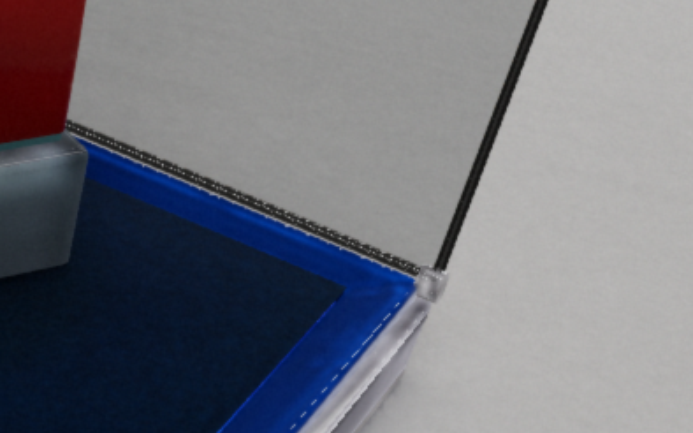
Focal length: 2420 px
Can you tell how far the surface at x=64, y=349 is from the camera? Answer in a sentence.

It's about 30.8cm away.

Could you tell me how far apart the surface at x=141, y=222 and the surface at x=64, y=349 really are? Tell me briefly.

Estimated: 3.4cm.

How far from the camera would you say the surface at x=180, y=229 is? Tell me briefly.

Roughly 33.7cm.

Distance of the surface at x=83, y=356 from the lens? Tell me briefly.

Around 30.7cm.

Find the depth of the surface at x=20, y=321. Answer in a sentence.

That's 31.1cm.

